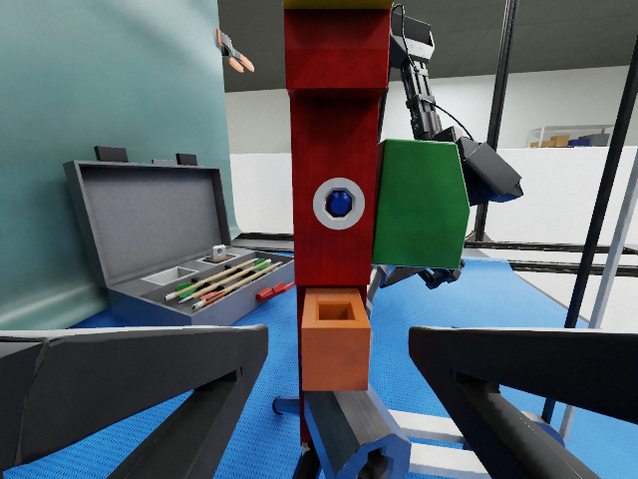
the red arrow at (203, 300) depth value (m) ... 0.324
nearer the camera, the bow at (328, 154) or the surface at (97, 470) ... bow at (328, 154)
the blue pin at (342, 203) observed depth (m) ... 0.093
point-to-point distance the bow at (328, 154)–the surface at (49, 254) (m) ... 0.443
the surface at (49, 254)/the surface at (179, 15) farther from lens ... surface at (179, 15)
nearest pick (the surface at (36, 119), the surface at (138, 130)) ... surface at (36, 119)
